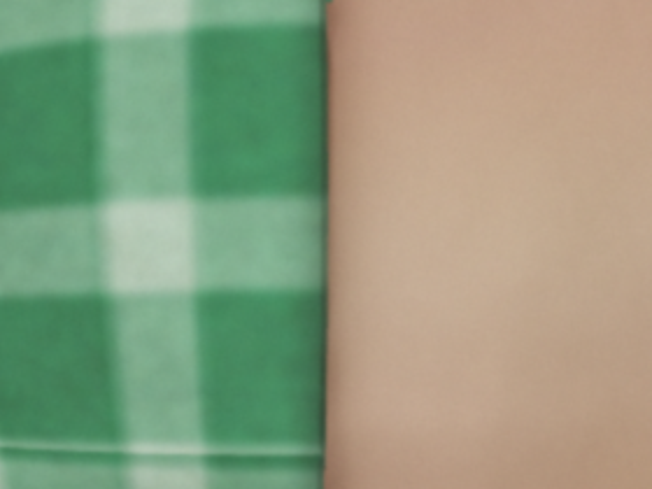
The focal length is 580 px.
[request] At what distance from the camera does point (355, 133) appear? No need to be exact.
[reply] 9 centimetres from the camera.
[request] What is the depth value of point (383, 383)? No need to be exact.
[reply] Somewhere near 9 centimetres.
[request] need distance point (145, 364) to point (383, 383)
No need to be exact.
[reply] Just about 4 centimetres.
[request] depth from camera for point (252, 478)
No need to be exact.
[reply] It's 9 centimetres away.
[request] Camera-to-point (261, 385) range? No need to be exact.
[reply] I'd say 9 centimetres.
